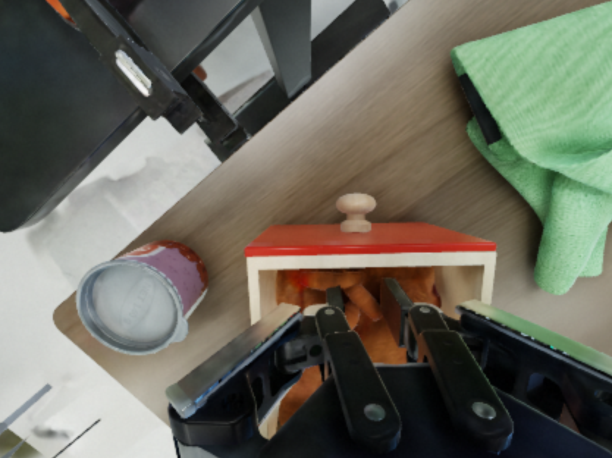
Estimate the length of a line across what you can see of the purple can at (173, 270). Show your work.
Physical span ≈ 5.5 cm
Edges: (144, 245), (203, 296)
Span in pixels = √((203 - 144)² + (296 - 245)²) = 78 px
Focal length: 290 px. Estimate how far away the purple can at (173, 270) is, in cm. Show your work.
Distance from the camera = focal length × physical span / span in pixels = 290 × 5.5 / 78 = 20.4 cm
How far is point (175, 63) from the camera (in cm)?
16.7
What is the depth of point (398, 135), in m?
0.20
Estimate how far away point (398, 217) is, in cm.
21.6
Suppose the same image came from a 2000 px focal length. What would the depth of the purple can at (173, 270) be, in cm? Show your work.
Distance from the camera = focal length × physical span / span in pixels = 2000 × 5.5 / 78 = 141.0 cm
